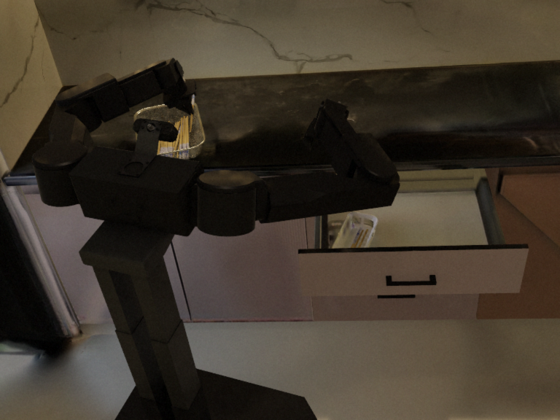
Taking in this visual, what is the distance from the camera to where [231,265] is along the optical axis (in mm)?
2360

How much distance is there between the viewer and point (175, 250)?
7.638 feet

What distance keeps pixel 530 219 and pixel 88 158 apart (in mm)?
1421

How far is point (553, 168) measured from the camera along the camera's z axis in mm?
2010

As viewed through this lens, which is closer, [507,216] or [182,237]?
[507,216]

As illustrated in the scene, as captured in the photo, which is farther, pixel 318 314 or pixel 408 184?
pixel 318 314

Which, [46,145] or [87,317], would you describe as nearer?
[46,145]

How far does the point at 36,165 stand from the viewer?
142.5 centimetres

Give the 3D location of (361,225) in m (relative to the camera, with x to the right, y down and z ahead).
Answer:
(0.251, 0.048, 2.054)

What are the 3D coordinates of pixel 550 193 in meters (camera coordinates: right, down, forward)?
(0.844, -0.051, 2.072)

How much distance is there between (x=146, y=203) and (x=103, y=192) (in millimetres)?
99

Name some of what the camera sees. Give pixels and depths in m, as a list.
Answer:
- metal mesh basket (200, 133): 2.123 m
- plastic tray (350, 228): 2.053 m

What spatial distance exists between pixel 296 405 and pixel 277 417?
0.070 meters

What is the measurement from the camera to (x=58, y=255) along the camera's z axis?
2378 mm

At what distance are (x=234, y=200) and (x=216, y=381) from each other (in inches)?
40.94

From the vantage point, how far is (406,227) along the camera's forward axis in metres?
2.056

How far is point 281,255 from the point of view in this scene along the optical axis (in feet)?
7.594

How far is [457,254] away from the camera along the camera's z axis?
1.756m
